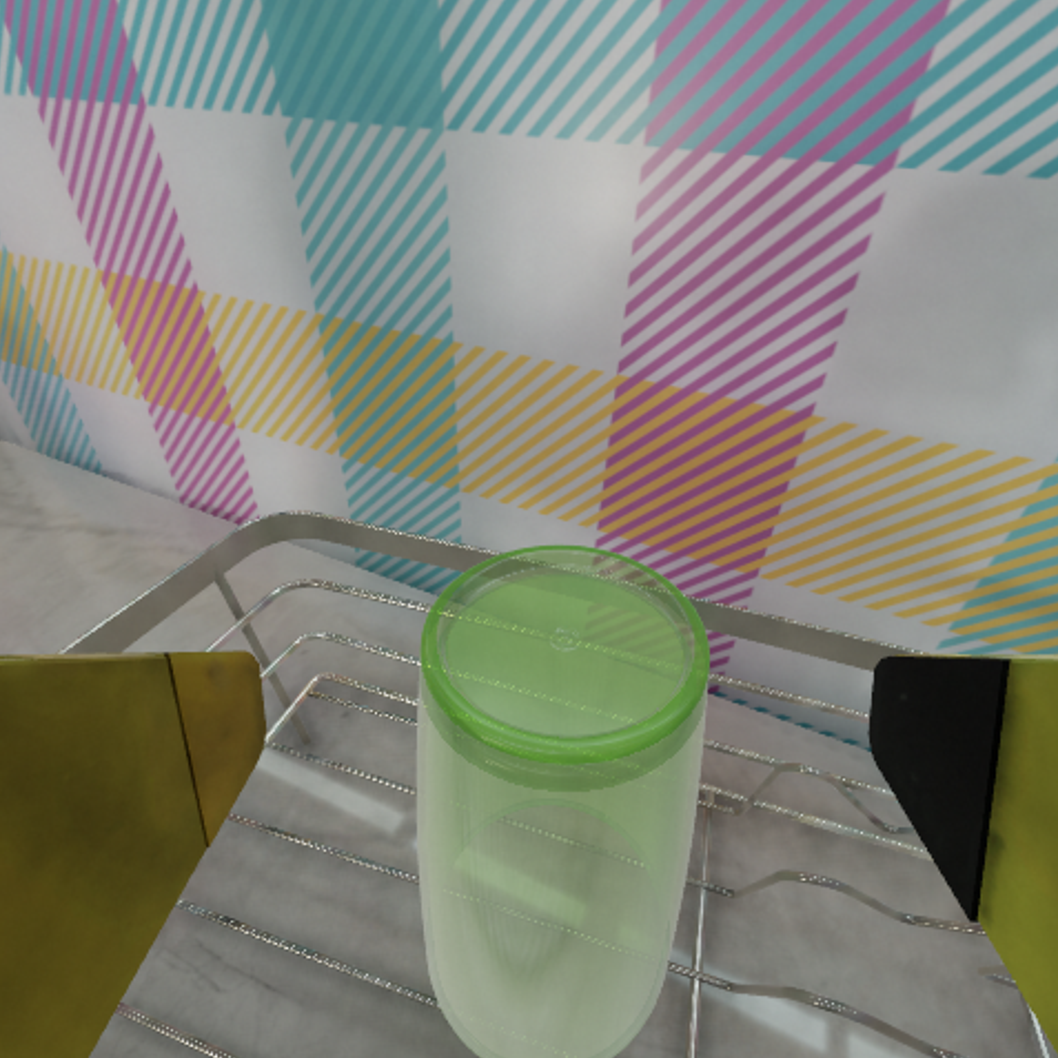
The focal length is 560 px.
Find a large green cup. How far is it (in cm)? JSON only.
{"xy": [511, 741], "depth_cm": 9.2}
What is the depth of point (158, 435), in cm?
42.1
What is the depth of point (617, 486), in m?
0.29
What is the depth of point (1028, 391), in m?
0.20
